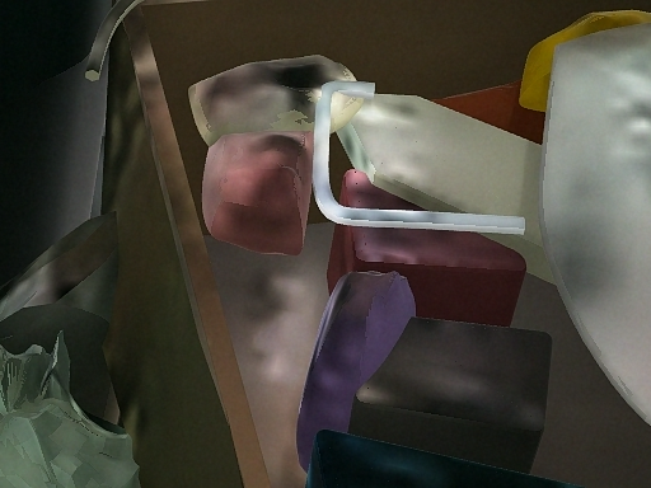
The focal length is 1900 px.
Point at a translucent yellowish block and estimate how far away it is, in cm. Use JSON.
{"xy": [291, 88], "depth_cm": 54.8}
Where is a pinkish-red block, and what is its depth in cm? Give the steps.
Pixel: (239, 209)
Opposite edges: (255, 251), (258, 132)
Apparent size = sqrt((258 - 255)**2 + (251 - 132)**2) = 119 px
Real size ~ 3.4 cm
Distance = focal length * real size / apparent size = 1900 * 3.4 / 119 = 54.3 cm
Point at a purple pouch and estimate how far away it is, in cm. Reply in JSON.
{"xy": [363, 322], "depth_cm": 49.7}
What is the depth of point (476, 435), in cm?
51.0
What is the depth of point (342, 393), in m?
0.508
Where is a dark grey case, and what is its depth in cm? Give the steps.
Pixel: (441, 380)
Opposite edges: (378, 367), (546, 405)
Apparent size = sqrt((546 - 378)**2 + (405 - 367)**2) = 172 px
Real size ~ 4.6 cm
Distance = focal length * real size / apparent size = 1900 * 4.6 / 172 = 50.8 cm
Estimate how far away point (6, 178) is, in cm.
60.9
